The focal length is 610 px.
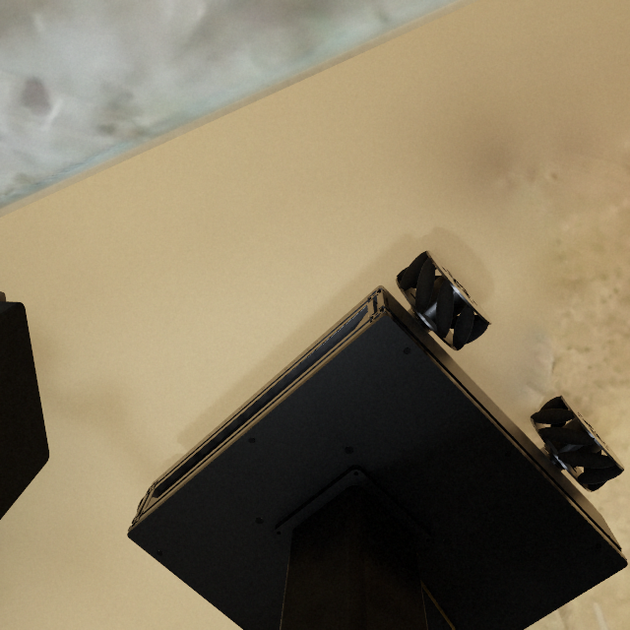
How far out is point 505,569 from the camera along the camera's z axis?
94.3cm

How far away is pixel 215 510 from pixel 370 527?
25.3 centimetres

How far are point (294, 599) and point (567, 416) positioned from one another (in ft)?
1.759

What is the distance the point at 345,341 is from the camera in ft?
2.810

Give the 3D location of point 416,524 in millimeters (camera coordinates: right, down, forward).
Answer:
(152, 311, 908)

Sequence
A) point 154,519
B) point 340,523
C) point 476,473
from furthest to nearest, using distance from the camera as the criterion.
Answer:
point 154,519, point 476,473, point 340,523

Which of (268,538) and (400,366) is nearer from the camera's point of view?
(400,366)

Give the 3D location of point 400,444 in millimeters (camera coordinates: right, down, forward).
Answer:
(122, 186, 876)

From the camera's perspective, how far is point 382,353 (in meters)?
0.829

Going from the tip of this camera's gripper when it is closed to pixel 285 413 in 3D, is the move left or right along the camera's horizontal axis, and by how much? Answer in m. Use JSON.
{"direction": "left", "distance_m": 0.046}

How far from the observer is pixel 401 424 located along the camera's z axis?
2.838ft

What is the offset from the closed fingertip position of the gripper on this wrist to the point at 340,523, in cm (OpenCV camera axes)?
(3.0, 27.4, 75.6)

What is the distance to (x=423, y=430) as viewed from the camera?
0.866 m

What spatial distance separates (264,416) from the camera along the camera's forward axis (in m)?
0.872

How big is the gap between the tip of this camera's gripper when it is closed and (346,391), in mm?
782

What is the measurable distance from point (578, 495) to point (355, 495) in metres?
0.382

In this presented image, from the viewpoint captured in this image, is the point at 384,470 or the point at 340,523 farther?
the point at 384,470

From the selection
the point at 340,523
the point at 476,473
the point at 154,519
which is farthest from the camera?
the point at 154,519

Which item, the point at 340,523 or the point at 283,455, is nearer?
the point at 340,523

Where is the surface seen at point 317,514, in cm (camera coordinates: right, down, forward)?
(0.4, 29.4, 90.0)

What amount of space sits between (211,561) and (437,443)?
0.409m

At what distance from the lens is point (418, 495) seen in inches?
35.61

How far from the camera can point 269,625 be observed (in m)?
1.008

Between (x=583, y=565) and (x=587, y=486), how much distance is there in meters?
0.137

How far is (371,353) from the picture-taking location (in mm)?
829

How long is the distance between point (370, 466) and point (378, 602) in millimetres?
215
